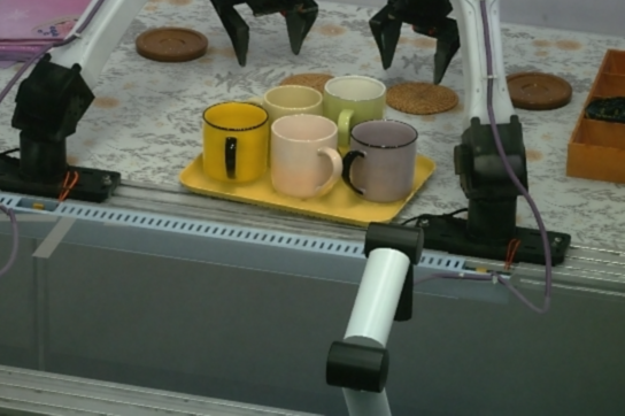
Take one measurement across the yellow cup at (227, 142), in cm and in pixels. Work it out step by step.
True size ≈ 8.8 cm
Edges: (202, 142), (267, 142)
Size in pixels = 267 − 202 = 65 px
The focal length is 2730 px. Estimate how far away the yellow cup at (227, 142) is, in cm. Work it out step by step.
Distance = focal length × true size / size in pixels = 2730 × 8.8 / 65 = 369.6 cm
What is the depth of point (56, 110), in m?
3.599
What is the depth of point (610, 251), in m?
3.528
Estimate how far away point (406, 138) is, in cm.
365.7
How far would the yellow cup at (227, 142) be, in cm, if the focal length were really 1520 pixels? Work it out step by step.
Distance = focal length × true size / size in pixels = 1520 × 8.8 / 65 = 205.8 cm
